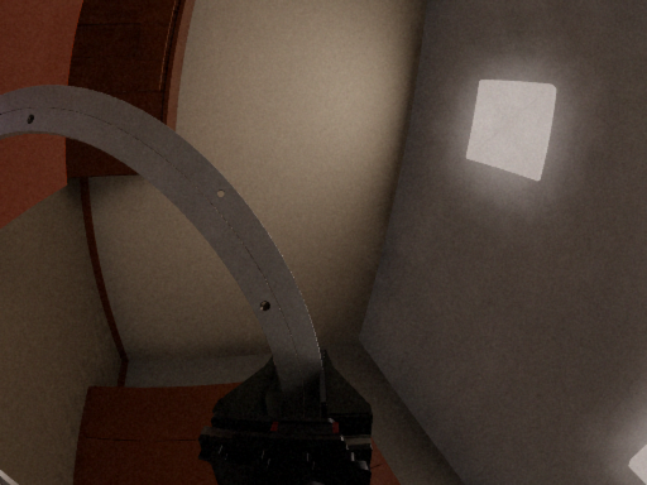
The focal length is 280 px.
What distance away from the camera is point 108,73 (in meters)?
0.58

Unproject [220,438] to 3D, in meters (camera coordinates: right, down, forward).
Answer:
(-0.048, 0.091, 0.103)

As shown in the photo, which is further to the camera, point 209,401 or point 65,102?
point 209,401

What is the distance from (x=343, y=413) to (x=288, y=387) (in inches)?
1.98

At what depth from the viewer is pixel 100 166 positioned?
4.201 ft

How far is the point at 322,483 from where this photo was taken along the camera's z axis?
0.10 meters

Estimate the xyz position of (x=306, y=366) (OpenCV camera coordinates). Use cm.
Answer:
(-1.0, 7.5, 16.0)

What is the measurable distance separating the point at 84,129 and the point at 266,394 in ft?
0.56

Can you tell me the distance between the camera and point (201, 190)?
0.13m

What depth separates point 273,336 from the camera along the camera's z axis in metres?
0.15

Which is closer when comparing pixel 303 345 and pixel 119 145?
pixel 119 145

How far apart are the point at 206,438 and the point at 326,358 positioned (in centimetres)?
9.8

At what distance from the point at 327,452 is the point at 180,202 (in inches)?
5.36

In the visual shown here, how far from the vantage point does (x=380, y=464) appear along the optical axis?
4.613 ft

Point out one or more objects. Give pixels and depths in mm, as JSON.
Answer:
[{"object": "circular frame ring", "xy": [96, 110], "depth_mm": 103}]

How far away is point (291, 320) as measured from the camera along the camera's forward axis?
0.505ft

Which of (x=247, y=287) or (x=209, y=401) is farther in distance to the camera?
(x=209, y=401)

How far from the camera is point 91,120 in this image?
0.10 meters
